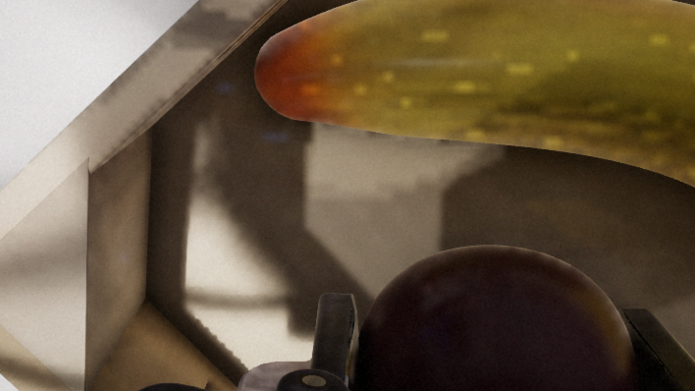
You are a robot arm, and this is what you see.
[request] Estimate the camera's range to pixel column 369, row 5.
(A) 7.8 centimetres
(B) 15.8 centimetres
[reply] B
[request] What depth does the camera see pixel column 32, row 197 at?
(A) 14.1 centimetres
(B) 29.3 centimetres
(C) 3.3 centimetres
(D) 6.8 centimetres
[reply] A
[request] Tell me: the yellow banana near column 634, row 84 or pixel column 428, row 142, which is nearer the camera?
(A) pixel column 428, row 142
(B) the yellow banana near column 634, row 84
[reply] B
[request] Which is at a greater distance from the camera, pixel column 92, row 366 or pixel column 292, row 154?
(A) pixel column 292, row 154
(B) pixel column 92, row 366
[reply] A
